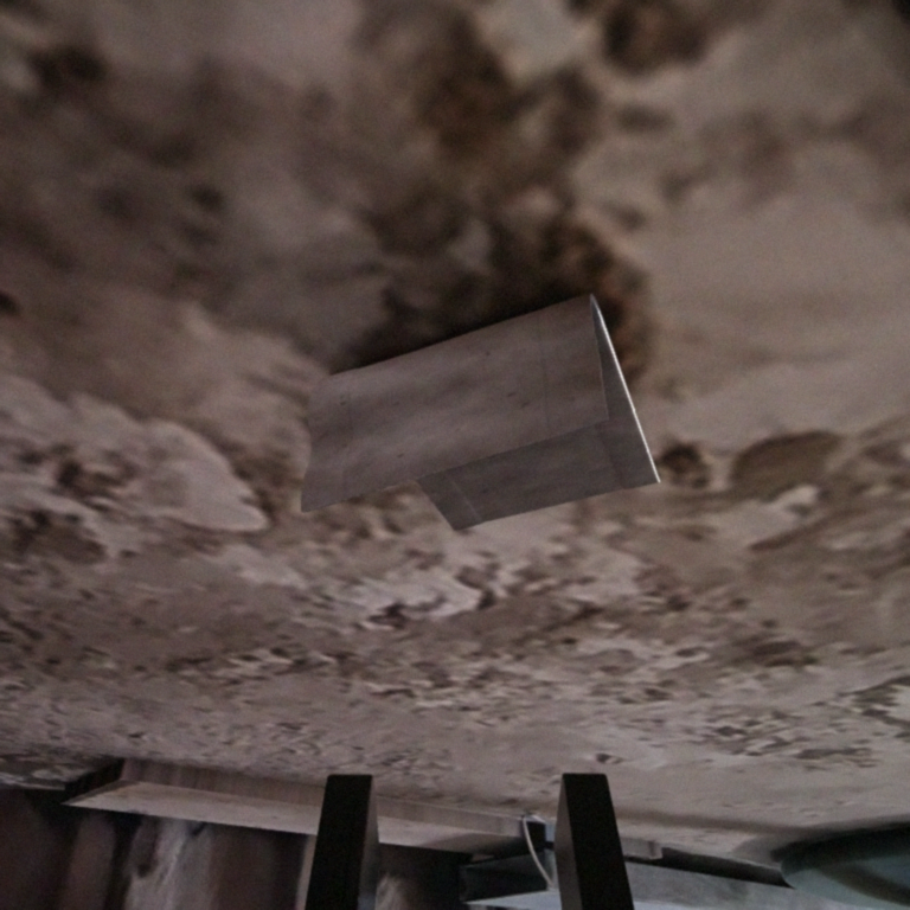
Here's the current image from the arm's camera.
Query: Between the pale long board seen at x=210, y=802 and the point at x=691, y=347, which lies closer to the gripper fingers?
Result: the point at x=691, y=347
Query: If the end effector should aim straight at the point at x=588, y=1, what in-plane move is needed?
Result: right: 1.5 cm, then up: 11.0 cm
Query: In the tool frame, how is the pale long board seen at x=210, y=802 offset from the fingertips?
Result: left: 14.8 cm, then down: 29.3 cm, then forward: 19.1 cm
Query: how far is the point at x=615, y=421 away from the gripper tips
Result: 8.2 cm
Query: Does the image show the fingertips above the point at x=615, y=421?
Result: no
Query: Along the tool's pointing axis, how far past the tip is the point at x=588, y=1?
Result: 3.9 cm
